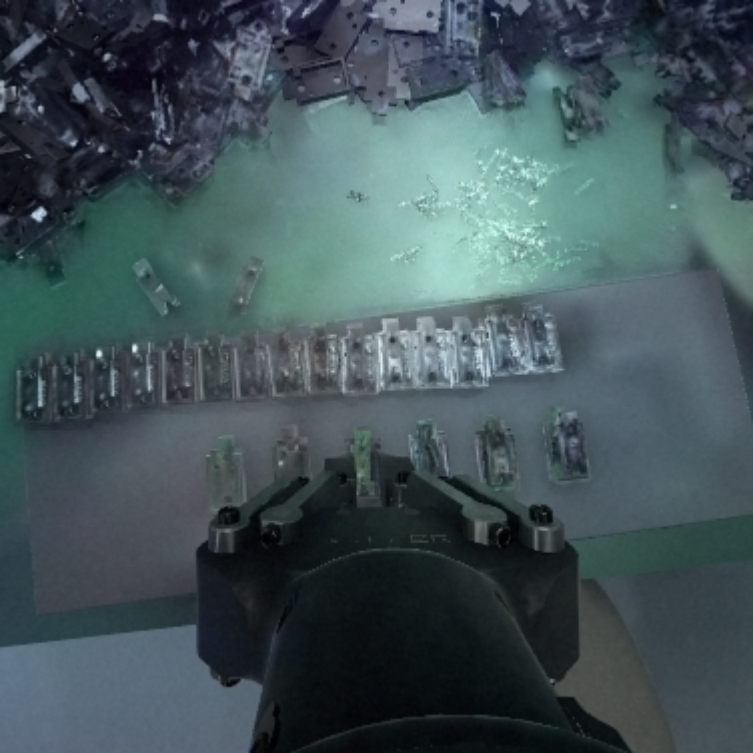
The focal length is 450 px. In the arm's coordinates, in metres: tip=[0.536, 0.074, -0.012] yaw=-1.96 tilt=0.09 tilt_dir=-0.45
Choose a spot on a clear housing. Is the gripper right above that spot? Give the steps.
Clear housing: pixel (533, 349)
Spot straight below the gripper: (363, 456)
Error right in the image ≈ 0.090 m
Error up in the image ≈ 0.053 m
Image right, in the arm's axes = (cos(yaw), sin(yaw)) = (cos(-1.96), sin(-1.96)) = (-0.379, -0.925)
Image up, in the arm's axes = (-sin(yaw), cos(yaw)) = (0.925, -0.379)
Move = error right · image right + error up · image up = 0.090 · (-0.379, -0.925) + 0.053 · (0.925, -0.379) = (0.015, -0.103) m
Goal = tip + move = (0.536, 0.074) + (0.015, -0.103) = (0.551, -0.029) m
Distance to move = √(0.015² + (-0.103)²) = 0.104 m
Lined up (within 0.02 m)? 0.104 ≥ 0.02, so no
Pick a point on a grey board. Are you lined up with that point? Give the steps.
Grey board: pixel (663, 385)
Spot straight below the gripper: (363, 456)
Error right in the image ≈ 0.160 m
Error up in the image ≈ 0.034 m
Image right, in the arm's axes = (cos(yaw), sin(yaw)) = (cos(-1.96), sin(-1.96)) = (-0.379, -0.925)
Image up, in the arm's axes = (-sin(yaw), cos(yaw)) = (0.925, -0.379)
Move = error right · image right + error up · image up = 0.160 · (-0.379, -0.925) + 0.034 · (0.925, -0.379) = (-0.029, -0.161) m
Goal = tip + move = (0.536, 0.074) + (-0.029, -0.161) = (0.507, -0.087) m
Distance to move = √((-0.029)² + (-0.161)²) = 0.164 m
Lined up (within 0.02 m)? 0.164 ≥ 0.02, so no
